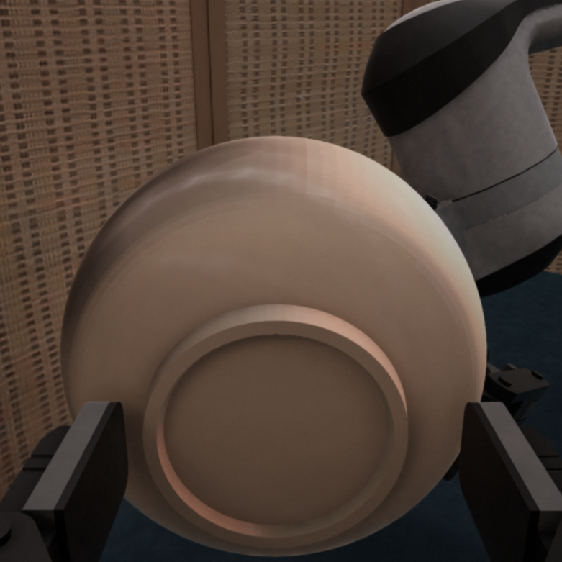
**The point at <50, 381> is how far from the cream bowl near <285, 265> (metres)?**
approx. 0.797 metres

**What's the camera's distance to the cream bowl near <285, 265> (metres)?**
approx. 0.135 metres

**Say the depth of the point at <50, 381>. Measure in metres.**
approx. 0.858 metres

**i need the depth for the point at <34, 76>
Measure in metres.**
approx. 0.737 metres

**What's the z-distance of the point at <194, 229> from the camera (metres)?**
approx. 0.139 metres

